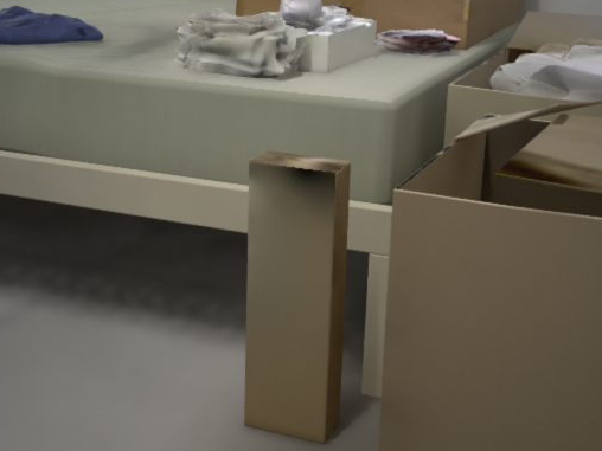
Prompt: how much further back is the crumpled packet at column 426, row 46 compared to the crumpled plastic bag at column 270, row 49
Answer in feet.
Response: 1.1

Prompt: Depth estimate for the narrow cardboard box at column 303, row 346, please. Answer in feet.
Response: 4.9

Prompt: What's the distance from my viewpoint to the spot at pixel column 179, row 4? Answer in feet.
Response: 8.9

